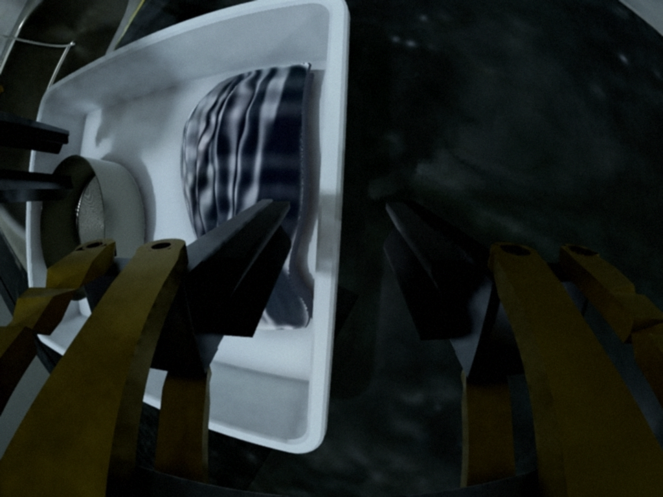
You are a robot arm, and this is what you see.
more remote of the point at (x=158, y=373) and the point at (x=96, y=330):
The point at (x=158, y=373)
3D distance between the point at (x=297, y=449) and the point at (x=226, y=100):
0.203 m
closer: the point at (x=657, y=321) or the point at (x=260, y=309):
The point at (x=657, y=321)
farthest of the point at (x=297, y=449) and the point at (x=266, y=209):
The point at (x=297, y=449)
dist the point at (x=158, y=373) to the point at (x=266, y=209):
0.159 m
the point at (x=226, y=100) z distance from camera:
0.170 m
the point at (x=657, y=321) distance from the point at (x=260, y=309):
0.082 m
